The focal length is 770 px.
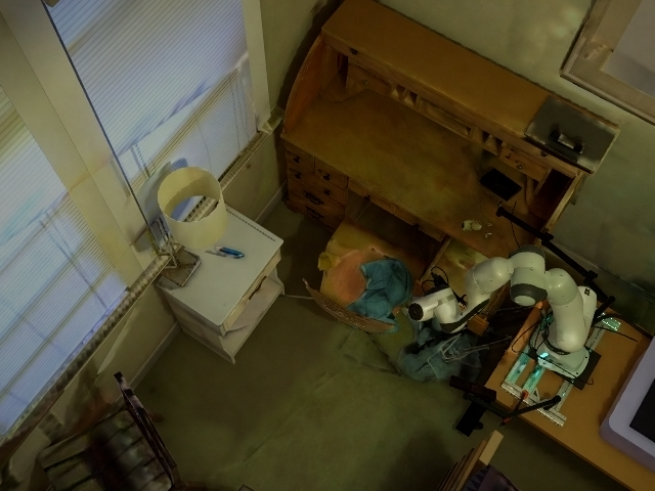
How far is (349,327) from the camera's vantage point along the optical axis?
12.951 ft

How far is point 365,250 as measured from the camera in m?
3.671

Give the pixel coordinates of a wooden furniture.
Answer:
[337,176]

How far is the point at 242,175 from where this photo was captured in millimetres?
3582

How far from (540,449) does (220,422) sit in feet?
5.123

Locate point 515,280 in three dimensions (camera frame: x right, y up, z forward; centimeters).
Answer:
(63.1, -11.9, 257.4)

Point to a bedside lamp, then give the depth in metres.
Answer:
(183, 231), 2.790 metres

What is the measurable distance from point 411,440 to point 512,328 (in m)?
0.786

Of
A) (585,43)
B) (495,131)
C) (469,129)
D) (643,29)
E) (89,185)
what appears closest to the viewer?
(89,185)

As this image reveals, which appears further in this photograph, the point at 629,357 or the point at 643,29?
the point at 629,357

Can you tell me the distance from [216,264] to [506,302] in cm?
158.9

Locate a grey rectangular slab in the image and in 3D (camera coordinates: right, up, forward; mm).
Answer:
[556, 115], at (912, 521, 3057)

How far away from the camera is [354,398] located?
3.801 m

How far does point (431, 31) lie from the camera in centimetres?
330.0

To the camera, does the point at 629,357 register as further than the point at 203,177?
Yes

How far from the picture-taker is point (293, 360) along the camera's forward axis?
387.4 cm

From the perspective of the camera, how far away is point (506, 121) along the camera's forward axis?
120.49 inches

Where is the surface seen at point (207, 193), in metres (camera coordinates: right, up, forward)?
(-0.470, 0.202, 2.992)

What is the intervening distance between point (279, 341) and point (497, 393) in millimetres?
1265

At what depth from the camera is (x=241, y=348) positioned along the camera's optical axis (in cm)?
389.6
